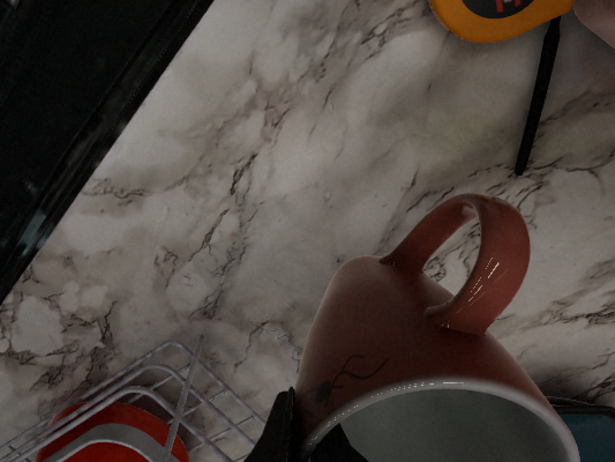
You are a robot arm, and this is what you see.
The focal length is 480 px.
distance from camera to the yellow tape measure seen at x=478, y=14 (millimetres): 220
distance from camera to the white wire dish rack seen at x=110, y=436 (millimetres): 227
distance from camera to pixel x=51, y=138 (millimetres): 282
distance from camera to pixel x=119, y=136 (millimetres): 281
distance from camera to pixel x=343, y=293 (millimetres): 183
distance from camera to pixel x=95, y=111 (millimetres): 279
